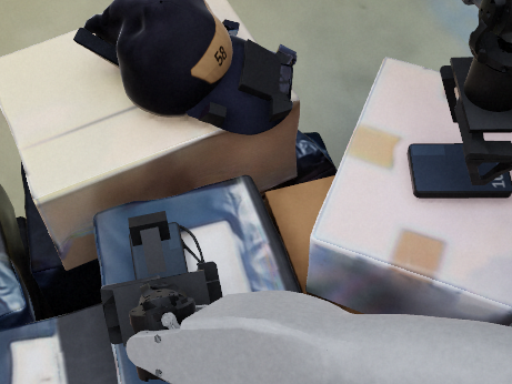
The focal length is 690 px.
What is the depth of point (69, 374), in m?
0.982
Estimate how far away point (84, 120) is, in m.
1.000
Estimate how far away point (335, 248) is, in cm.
78.1
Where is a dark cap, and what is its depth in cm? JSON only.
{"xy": [208, 56], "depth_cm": 90.7}
